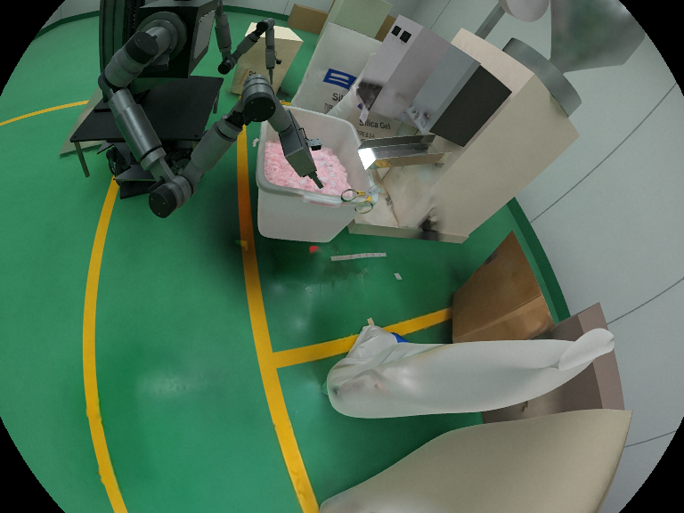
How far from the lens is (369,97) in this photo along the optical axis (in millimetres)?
892

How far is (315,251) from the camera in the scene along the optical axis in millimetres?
1029

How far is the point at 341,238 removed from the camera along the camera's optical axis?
3.666 ft

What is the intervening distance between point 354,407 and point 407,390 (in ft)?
0.696

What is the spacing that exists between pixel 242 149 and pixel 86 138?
30.25 inches

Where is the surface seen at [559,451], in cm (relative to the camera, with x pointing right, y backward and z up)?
(43.9, -28.2, -39.4)

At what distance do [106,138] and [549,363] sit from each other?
1110 mm

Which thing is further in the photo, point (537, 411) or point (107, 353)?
point (537, 411)

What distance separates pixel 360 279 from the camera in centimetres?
104.8

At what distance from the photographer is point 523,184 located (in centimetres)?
104.7

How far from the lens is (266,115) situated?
38.2cm

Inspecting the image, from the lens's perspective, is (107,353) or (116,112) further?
(107,353)

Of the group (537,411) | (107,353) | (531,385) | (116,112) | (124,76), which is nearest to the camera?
(531,385)

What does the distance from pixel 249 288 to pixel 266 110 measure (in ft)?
2.022

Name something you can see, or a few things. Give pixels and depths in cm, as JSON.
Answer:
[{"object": "shiny metal channel", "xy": [408, 151], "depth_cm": 91.5}, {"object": "large white plastic bin", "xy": [312, 220], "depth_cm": 87.9}, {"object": "white sack", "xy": [383, 373], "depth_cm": 43.6}, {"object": "brown cardboard box", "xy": [484, 309], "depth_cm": 94.3}, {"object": "yellow handled scissors", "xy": [373, 190], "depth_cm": 85.3}]

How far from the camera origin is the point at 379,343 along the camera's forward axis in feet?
2.777

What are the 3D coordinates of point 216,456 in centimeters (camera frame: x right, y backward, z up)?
(-35.9, -53.0, -57.3)

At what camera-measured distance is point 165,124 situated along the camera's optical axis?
62.6 centimetres
